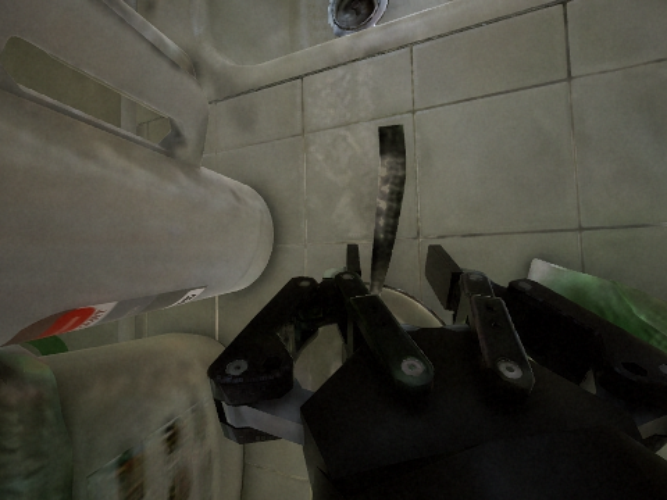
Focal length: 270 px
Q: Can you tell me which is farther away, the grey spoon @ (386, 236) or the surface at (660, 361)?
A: the grey spoon @ (386, 236)
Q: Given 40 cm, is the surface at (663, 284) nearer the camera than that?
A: yes
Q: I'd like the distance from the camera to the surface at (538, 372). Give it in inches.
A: ~3.1 in
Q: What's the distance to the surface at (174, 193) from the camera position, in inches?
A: ~6.8 in
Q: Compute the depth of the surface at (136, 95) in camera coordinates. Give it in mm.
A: ~159 mm
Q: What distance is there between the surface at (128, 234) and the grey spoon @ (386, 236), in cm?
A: ~14.2 cm
